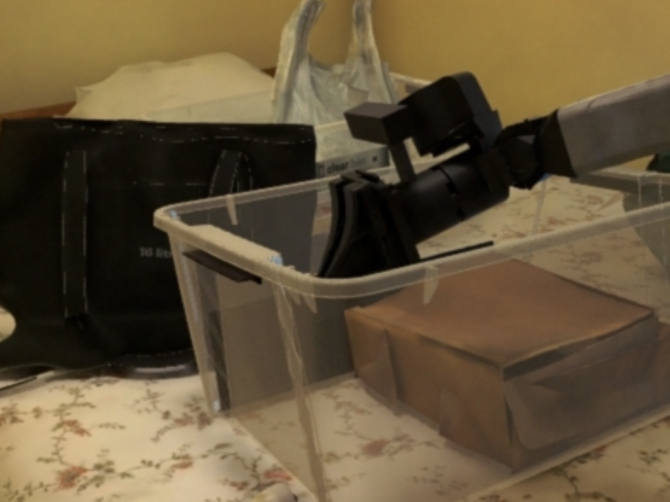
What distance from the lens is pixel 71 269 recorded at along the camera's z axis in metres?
1.164

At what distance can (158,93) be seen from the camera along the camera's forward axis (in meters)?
2.087

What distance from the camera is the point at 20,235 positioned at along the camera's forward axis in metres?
1.179

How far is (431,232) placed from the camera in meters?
0.783

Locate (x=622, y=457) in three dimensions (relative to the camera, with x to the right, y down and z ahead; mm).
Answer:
(299, 215, 950)

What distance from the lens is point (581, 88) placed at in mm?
2306

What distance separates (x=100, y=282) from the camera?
117.9cm

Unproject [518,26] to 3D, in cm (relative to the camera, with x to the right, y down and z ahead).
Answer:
(48.7, -59.8, 240.7)

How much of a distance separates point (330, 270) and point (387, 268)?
0.048 m

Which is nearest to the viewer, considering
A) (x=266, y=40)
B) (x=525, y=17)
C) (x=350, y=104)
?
(x=350, y=104)

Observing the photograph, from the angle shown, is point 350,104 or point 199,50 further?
point 199,50

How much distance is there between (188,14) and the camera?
241.4 cm

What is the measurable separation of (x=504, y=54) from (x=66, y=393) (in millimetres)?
1702

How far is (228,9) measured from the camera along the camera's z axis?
2.492 m

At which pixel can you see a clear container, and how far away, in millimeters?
(461, 346), 800 millimeters

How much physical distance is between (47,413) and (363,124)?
23.22 inches

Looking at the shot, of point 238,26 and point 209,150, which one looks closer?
point 209,150

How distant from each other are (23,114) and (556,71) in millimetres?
1350

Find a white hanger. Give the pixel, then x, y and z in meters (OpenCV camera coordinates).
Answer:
(34, 378), at (-0.393, 0.168, 1.162)
